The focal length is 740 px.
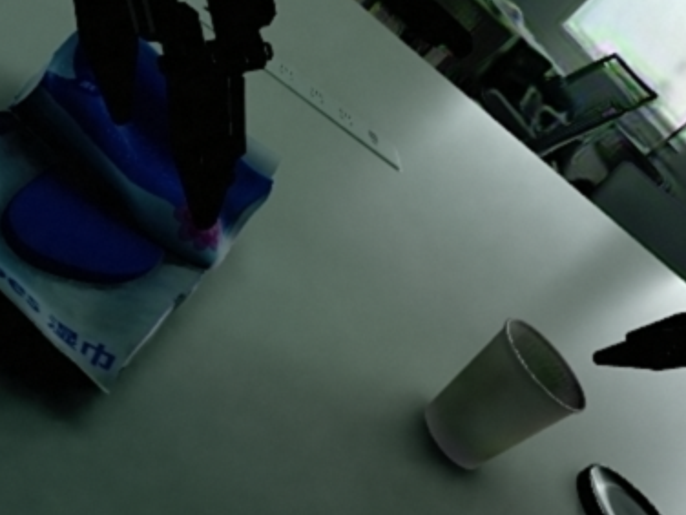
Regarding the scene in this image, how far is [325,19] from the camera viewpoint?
108.3cm

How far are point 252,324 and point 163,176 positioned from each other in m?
0.10

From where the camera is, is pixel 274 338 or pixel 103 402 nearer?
pixel 103 402

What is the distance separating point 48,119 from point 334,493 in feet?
0.80

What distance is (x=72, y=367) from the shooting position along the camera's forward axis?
329 millimetres

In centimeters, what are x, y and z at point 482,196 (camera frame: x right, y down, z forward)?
(19.1, -8.4, 101.4)

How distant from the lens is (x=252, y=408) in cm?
39.5

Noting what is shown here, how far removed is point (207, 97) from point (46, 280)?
0.554 feet

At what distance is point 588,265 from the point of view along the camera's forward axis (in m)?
1.17

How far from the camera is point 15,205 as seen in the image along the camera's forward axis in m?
0.35

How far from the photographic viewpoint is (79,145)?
379 millimetres

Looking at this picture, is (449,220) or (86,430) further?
(449,220)

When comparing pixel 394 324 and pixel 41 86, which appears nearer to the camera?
pixel 41 86

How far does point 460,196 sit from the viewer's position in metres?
0.94

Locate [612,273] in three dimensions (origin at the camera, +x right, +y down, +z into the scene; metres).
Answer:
(0.457, 0.026, 1.261)

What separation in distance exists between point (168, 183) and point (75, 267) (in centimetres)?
7.9

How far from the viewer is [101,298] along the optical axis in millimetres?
357
